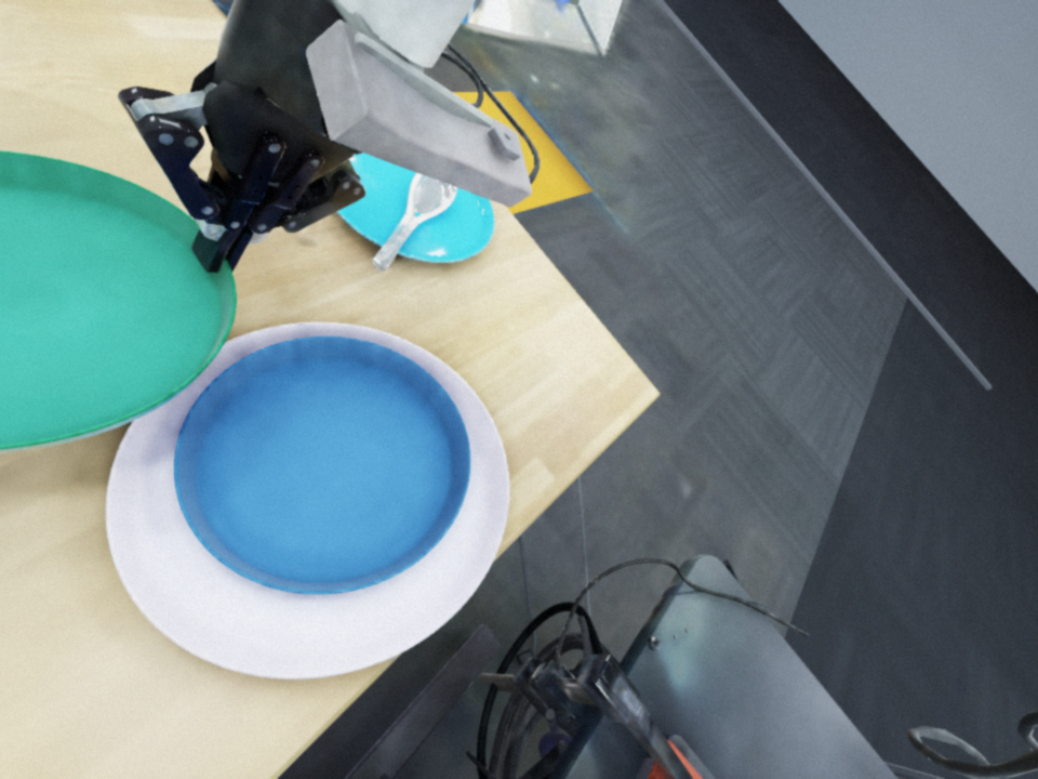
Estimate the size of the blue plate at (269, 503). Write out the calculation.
Actual size ≈ 18.4 cm
Edges: (322, 336), (322, 593)
Apparent size = 593 - 336 = 257 px
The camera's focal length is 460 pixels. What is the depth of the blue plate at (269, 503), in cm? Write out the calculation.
Distance = focal length * actual size / apparent size = 460 * 18.4 / 257 = 32.9 cm
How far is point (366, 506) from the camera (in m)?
0.333
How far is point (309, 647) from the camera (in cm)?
28.1
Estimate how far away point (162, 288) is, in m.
0.286
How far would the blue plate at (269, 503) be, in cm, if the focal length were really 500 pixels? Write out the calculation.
Distance = focal length * actual size / apparent size = 500 * 18.4 / 257 = 35.8 cm
